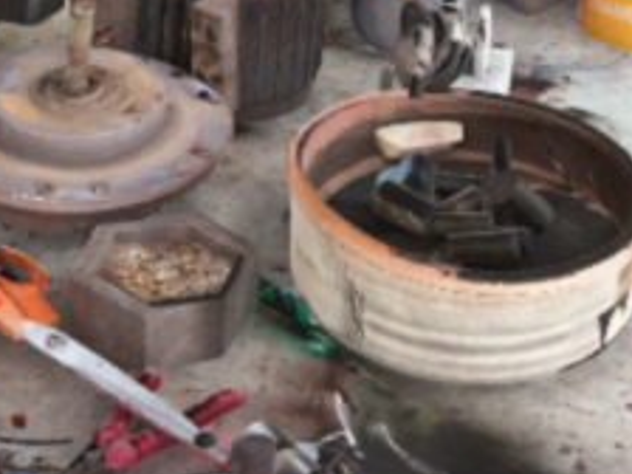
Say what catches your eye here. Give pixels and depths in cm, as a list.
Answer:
- stepped metal motor disc (26,108): 149.2 cm
- orange handled scissors (1,311): 138.4 cm
- colorful round can (624,7): 175.1 cm

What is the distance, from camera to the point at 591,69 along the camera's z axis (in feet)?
5.71

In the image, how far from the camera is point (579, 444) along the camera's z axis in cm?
136.4

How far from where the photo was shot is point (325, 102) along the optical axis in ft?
5.49

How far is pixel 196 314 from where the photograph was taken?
1383mm

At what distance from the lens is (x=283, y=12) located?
5.261 feet

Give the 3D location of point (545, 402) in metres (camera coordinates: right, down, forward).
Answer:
(0.131, 0.094, 1.396)

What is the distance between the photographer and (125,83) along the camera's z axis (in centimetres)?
152.2

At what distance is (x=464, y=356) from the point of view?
4.508 ft

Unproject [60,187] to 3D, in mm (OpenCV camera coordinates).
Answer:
(-152, -29, 1453)

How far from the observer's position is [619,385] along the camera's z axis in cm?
141.5
